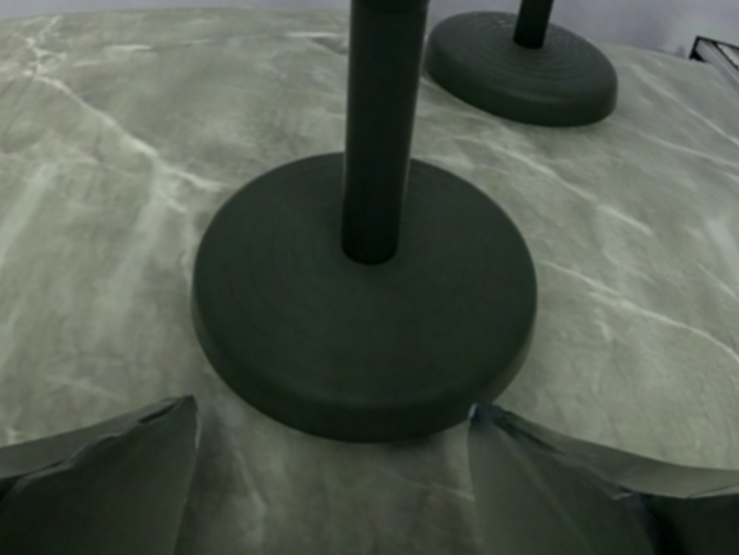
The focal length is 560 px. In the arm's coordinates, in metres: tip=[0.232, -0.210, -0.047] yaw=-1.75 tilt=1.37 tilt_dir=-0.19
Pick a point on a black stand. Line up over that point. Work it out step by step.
Black stand: at (337, 255)
Where the gripper would land: (325, 450)
Gap right in the image ≈ 0.002 m
Gap up in the image ≈ 0.054 m
Image right, in the arm's axes = (cos(yaw), sin(yaw)) = (cos(-1.75), sin(-1.75)) = (-0.178, -0.984)
Image up, in the arm's axes = (-sin(yaw), cos(yaw)) = (0.984, -0.178)
Move = gap right × image right + gap up × image up = 0.002 × (-0.178, -0.984) + 0.054 × (0.984, -0.178) = (0.053, -0.012) m
Goal = tip + move = (0.232, -0.210) + (0.053, -0.012) = (0.285, -0.222) m
Distance to move = √(0.053² + (-0.012)²) = 0.054 m
Lined up already (within 0.02 m)? 0.054 ≥ 0.02, so no
